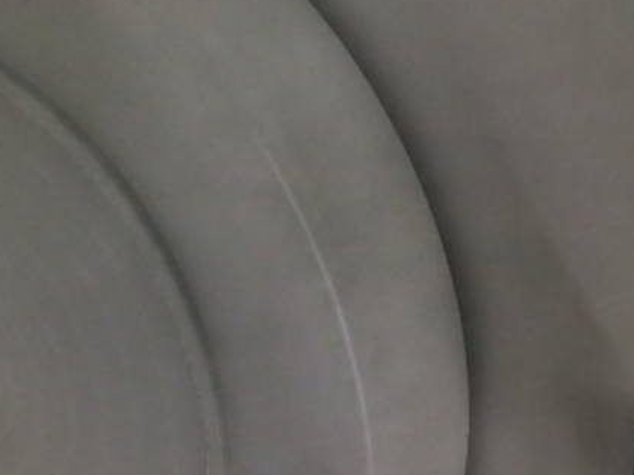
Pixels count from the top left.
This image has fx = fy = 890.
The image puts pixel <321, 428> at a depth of 12.6 centimetres.
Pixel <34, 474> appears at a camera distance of 16.1 centimetres.
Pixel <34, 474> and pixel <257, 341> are 6.2 centimetres apart.
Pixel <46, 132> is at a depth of 13.4 centimetres.
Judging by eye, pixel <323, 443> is 12.7 centimetres from the camera.
